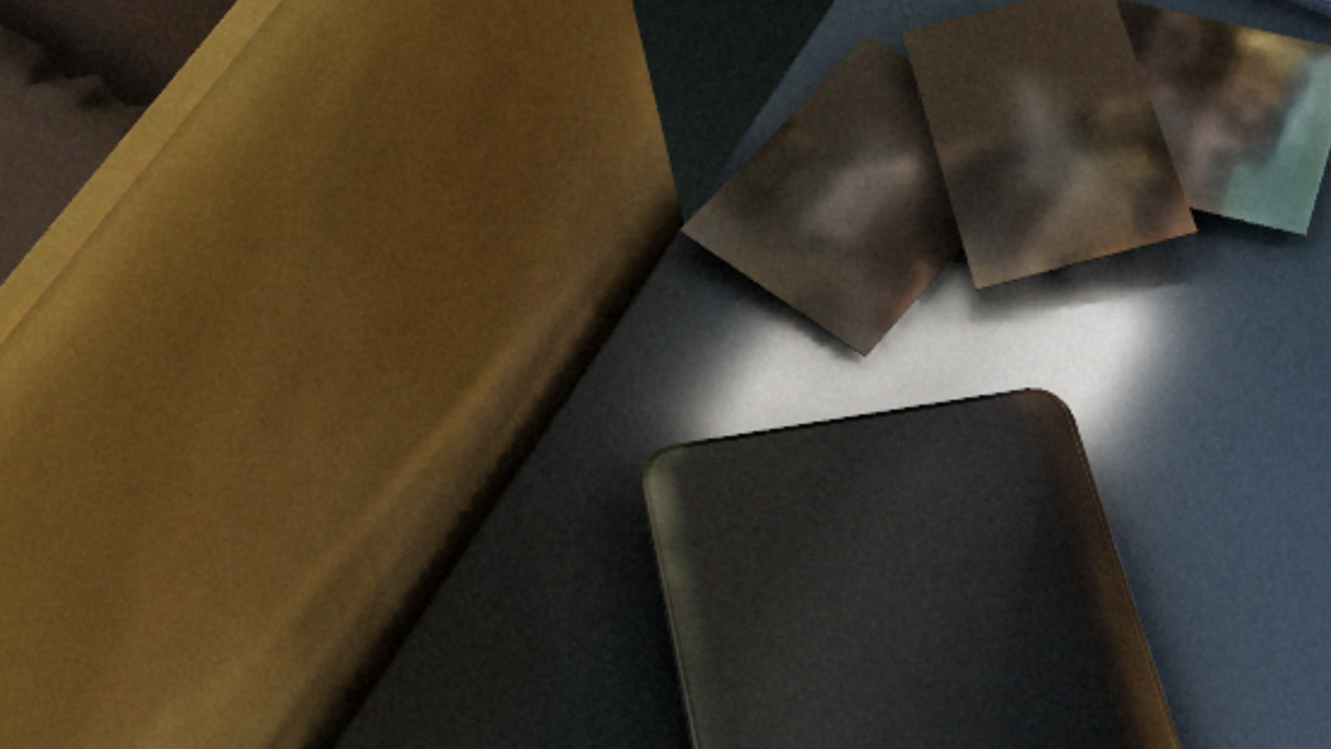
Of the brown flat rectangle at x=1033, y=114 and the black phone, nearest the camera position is the black phone.
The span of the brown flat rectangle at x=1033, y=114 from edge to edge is 4 centimeters.
